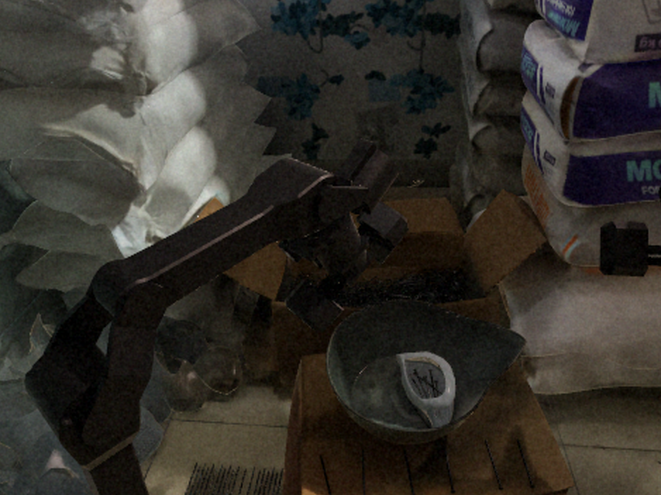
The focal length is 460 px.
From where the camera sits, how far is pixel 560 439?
893 millimetres

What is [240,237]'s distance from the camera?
0.39 meters

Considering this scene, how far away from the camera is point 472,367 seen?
2.418 ft

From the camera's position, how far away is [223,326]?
3.440 feet

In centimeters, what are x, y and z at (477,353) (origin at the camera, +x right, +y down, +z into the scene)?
(23.8, 17.1, 73.8)

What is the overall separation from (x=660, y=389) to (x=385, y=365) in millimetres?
640

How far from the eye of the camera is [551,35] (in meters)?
0.82

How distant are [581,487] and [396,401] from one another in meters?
0.40

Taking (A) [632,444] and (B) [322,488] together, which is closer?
(B) [322,488]

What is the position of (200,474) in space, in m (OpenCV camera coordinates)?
(-0.247, 0.432, 0.877)

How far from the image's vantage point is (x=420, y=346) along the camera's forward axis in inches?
31.60

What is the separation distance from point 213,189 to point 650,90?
0.84 meters

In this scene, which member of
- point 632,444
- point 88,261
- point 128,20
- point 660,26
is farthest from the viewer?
point 88,261

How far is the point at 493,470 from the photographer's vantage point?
2.108 feet

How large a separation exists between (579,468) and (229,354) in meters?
0.74

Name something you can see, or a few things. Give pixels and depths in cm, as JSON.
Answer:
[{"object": "gray spouted pan", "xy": [371, 347], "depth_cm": 80.3}]

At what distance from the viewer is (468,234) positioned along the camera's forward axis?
1.06m

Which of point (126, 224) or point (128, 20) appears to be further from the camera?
point (126, 224)
